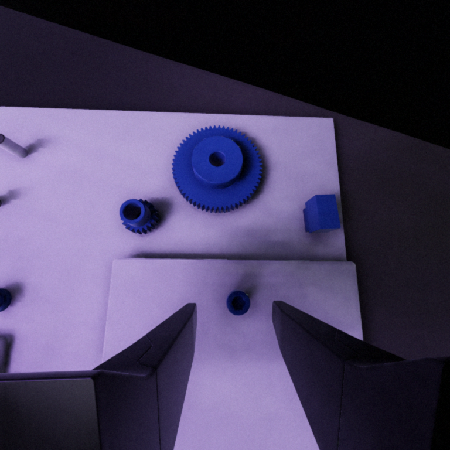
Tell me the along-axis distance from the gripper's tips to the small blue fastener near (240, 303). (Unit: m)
0.016 m
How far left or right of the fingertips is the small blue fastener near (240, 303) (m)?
right by 0.005 m
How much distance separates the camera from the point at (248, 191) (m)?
0.149 m
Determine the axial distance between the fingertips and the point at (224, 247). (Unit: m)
0.050 m
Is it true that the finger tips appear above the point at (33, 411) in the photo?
yes
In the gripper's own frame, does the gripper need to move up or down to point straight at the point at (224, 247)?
up
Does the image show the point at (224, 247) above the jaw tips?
yes
